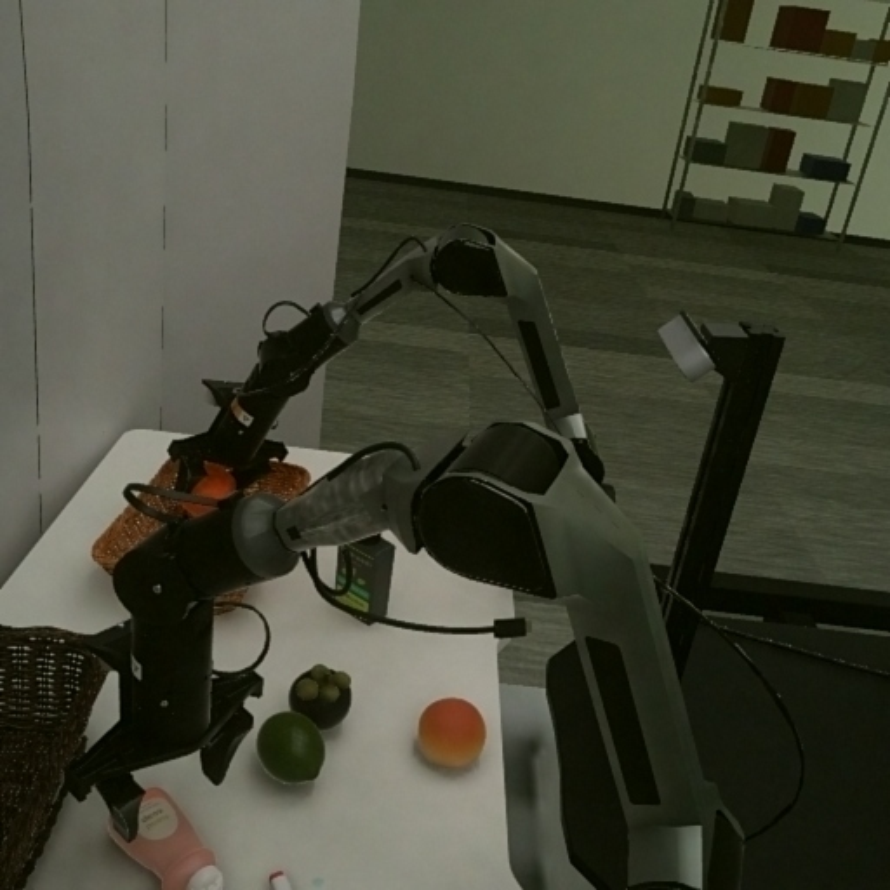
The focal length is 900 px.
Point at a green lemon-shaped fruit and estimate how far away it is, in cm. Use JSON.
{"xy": [291, 739], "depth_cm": 82.7}
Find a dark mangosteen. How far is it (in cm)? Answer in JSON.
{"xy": [322, 697], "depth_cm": 88.0}
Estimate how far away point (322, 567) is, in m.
1.174
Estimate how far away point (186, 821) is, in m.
0.765
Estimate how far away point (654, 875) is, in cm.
52.6
